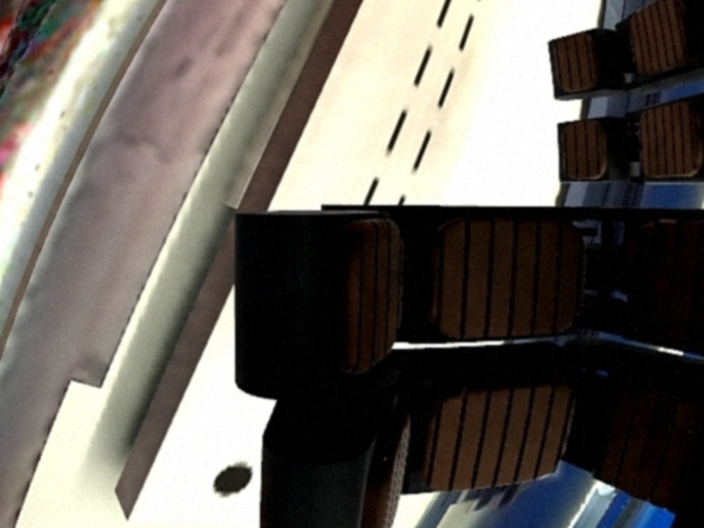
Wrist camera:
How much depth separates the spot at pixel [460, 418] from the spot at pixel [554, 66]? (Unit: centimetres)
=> 7.2 cm
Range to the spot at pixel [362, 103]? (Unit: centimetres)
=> 13.5 cm
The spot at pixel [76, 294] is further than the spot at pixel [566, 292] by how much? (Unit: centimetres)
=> 5.4 cm
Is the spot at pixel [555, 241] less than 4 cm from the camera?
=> No
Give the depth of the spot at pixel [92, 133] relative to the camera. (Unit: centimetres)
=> 11.5 cm
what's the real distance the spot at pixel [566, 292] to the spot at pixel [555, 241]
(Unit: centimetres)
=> 0.8 cm
